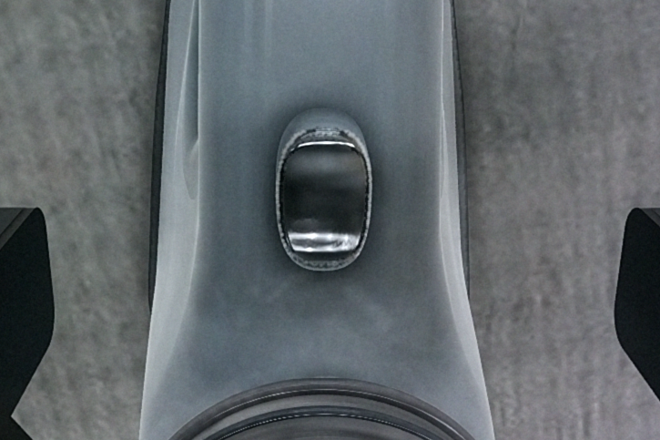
Q: which way to nudge the arm for pixel (x=588, y=15), left or right
A: right
Q: Report the horizontal and vertical correction that brings the gripper in line with pixel (x=582, y=113). Answer in cm.
A: 6.0 cm to the right / 0.5 cm up
Q: Along the gripper frame's vertical axis, how far is pixel (x=588, y=15) from where the gripper points? Answer in cm.
A: 2.7 cm up
